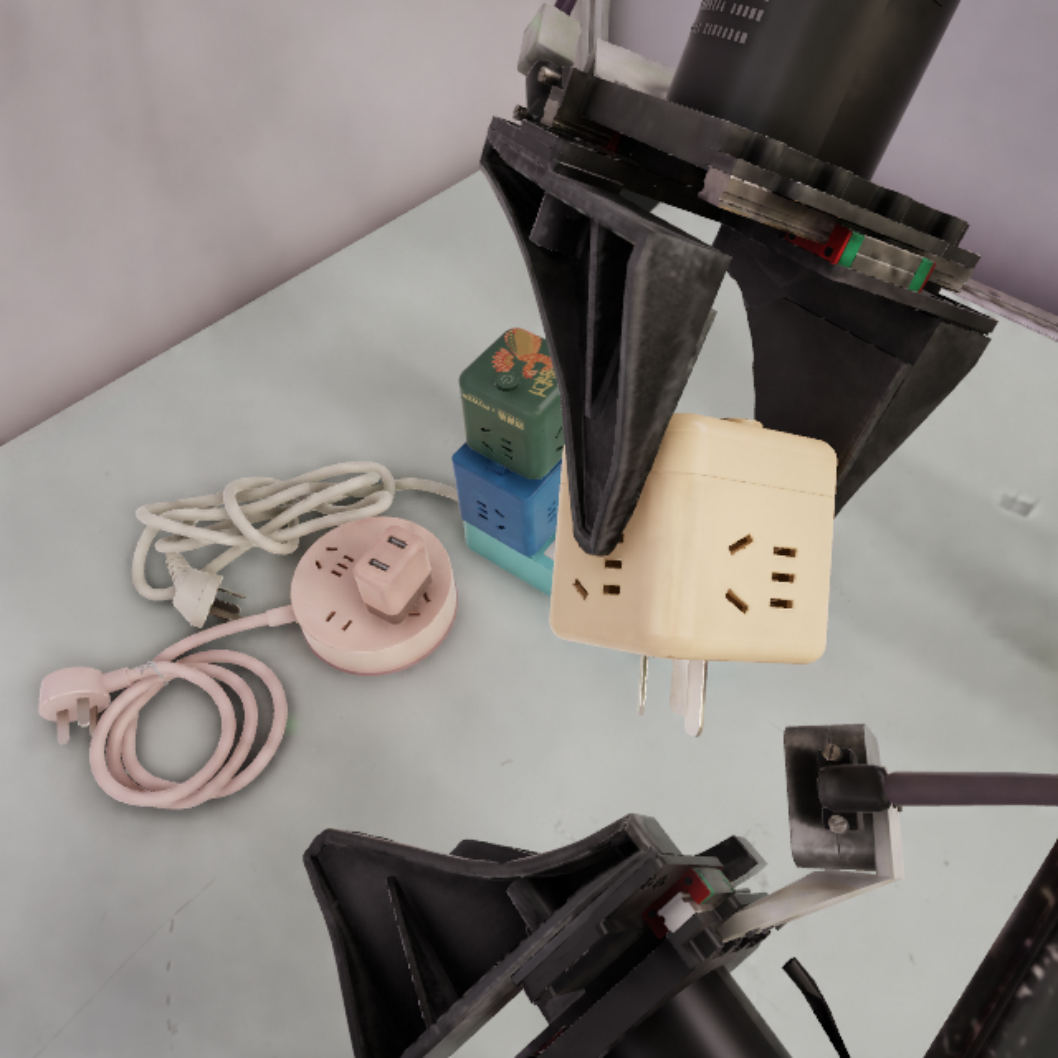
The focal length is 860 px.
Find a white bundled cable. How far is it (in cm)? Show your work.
Pixel: (200, 604)
Endpoints: (132, 578), (388, 508)
Size in pixels = sqrt((388 - 132)^2 + (578 - 508)^2) = 265 px
Real size: about 17.5 cm
Depth = focal length * real size / size in pixels = 860 * 17.5 / 265 = 56.8 cm
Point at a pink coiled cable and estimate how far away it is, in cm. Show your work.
Pixel: (80, 700)
Endpoints: (91, 742), (287, 718)
Size in pixels = sqrt((287 - 91)^2 + (742 - 718)^2) = 197 px
Real size: about 10.9 cm
Depth = focal length * real size / size in pixels = 860 * 10.9 / 197 = 47.6 cm
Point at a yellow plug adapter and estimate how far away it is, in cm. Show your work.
Pixel: (751, 521)
Endpoints: (554, 564), (829, 585)
Size in pixels = sqrt((829 - 554)^2 + (585 - 564)^2) = 276 px
Real size: about 7.1 cm
Depth = focal length * real size / size in pixels = 860 * 7.1 / 276 = 22.1 cm
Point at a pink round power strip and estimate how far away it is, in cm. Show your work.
Pixel: (354, 629)
Endpoints: (328, 664), (421, 527)
Size in pixels = sqrt((421 - 328)^2 + (664 - 527)^2) = 166 px
Real size: about 10.4 cm
Depth = focal length * real size / size in pixels = 860 * 10.4 / 166 = 53.9 cm
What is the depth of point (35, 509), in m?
0.62
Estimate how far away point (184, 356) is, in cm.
71.0
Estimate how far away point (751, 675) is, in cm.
52.2
